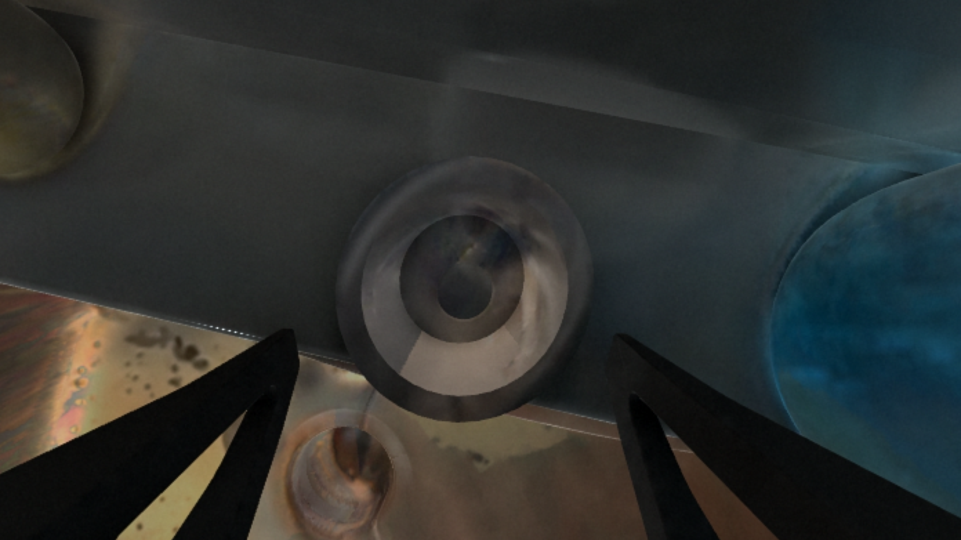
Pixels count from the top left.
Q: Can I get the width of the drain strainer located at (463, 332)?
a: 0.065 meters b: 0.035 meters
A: a
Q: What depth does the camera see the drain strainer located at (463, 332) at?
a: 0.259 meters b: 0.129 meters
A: b
